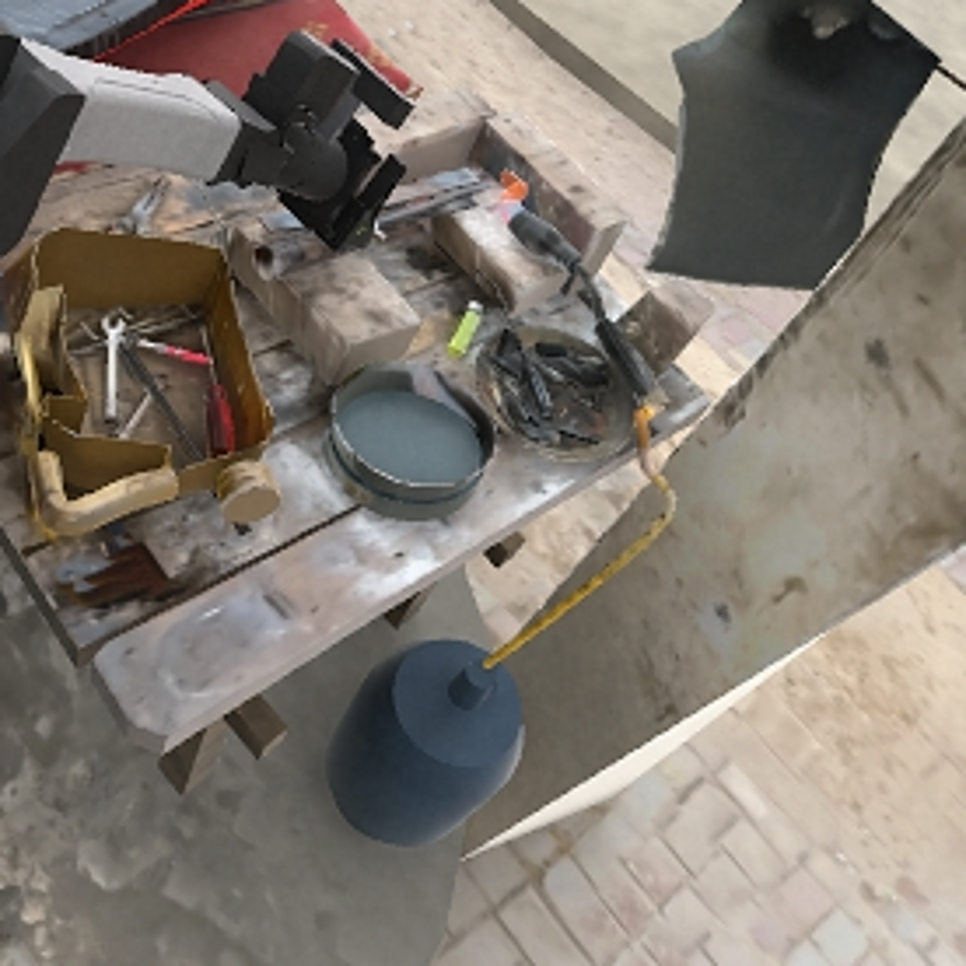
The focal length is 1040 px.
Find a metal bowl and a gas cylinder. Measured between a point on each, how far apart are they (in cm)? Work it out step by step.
Metal bowl: at (617, 404), depth ≈ 110.7 cm
Gas cylinder: at (428, 708), depth ≈ 135.1 cm
Gap in the image plane ≈ 41.9 cm
Depth gap = 135.1 - 110.7 = 24.4 cm
Straight-line distance = √(gap in the image plane² + depth gap²) = √(41.9² + 24.4²) = 48.5 cm
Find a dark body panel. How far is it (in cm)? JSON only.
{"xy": [789, 173], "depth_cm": 118.2}
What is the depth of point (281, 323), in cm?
107.7
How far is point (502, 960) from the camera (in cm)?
197.1
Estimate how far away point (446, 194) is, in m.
1.19
